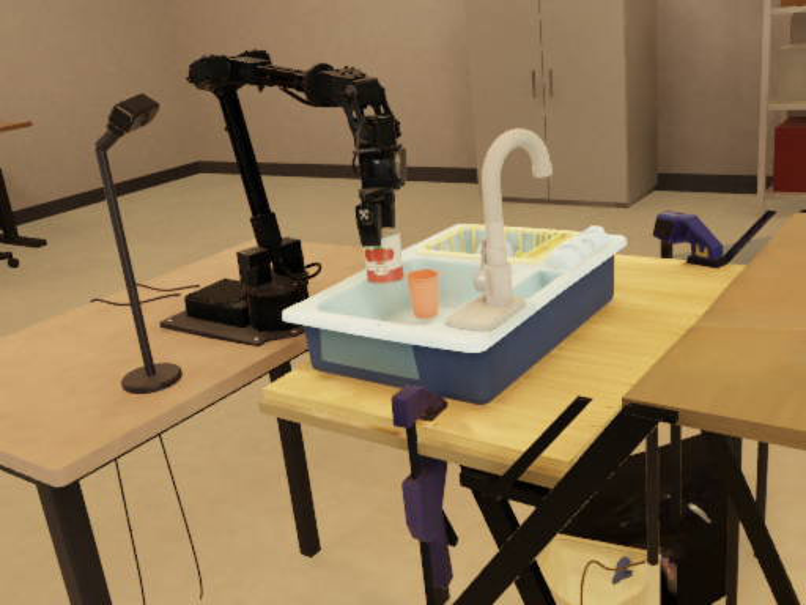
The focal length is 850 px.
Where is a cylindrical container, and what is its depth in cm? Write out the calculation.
Location: (377, 257)
Opposite edges: (365, 258), (401, 254)
Apparent span = √((401 - 365)² + (258 - 254)²) = 36 px
Actual span ≈ 4.3 cm
Distance = focal length · actual span / apparent span = 850 · 4.3 / 36 = 101.5 cm
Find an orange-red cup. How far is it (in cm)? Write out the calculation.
Location: (427, 292)
Opposite edges: (422, 269), (422, 317)
Apparent span = 317 - 269 = 48 px
Actual span ≈ 6.3 cm
Distance = focal length · actual span / apparent span = 850 · 6.3 / 48 = 111.6 cm
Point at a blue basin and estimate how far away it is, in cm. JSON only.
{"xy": [587, 296], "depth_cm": 103.4}
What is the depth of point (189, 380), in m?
1.080
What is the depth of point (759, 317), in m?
0.818
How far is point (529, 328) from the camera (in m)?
0.915
